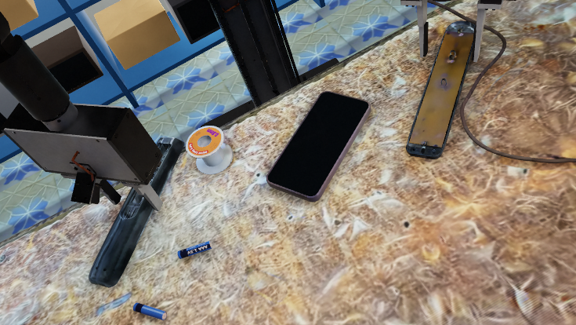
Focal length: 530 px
- I wonder if the solder wire reel seen at (220,155) is further away from the camera than the brown power cord seen at (512,155). (yes/no)
- yes
- The dark remote control seen at (111,271) — depth? Use m.
- The camera is 0.648 m from the dark remote control seen at (111,271).
- Estimate how far from the lens the surface at (110,67) is. Use m.
- I'd say 2.240 m.
